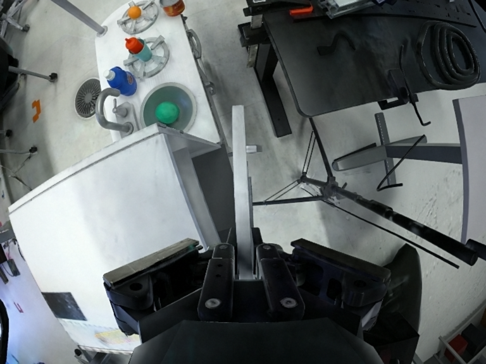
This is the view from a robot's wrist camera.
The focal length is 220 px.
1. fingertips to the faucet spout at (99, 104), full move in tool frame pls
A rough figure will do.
left: 31 centimetres, up: 18 centimetres, forward: 24 centimetres
